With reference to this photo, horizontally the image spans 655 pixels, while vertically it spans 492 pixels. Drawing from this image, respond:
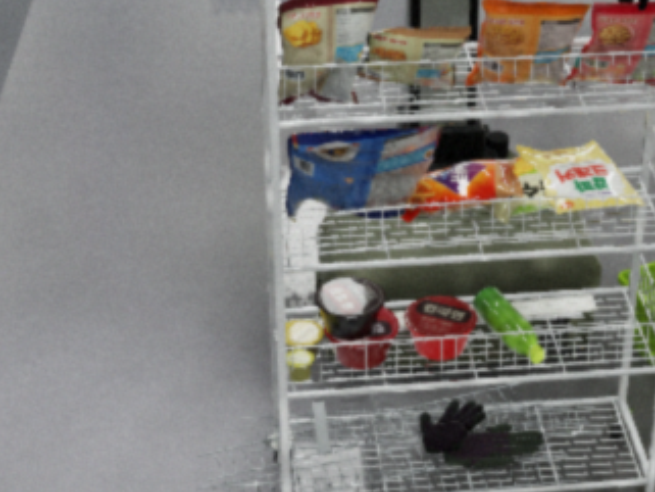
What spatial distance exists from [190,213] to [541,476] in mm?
1357

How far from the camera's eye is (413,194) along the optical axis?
308.0 centimetres

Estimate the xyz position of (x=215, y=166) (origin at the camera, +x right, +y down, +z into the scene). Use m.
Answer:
(-0.282, -0.201, 4.593)

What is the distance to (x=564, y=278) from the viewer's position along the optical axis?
369.6 cm

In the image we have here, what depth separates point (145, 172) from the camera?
457.1 centimetres

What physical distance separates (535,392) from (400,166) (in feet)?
3.067

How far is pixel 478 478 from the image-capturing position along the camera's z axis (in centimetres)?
352.1

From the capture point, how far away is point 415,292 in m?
3.689

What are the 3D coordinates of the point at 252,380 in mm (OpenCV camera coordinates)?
(-158, 284, 3813)

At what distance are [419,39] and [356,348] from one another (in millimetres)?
618

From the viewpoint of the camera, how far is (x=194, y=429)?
3675 millimetres

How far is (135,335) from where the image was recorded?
3.962 m

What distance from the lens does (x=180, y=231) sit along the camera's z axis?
4328mm
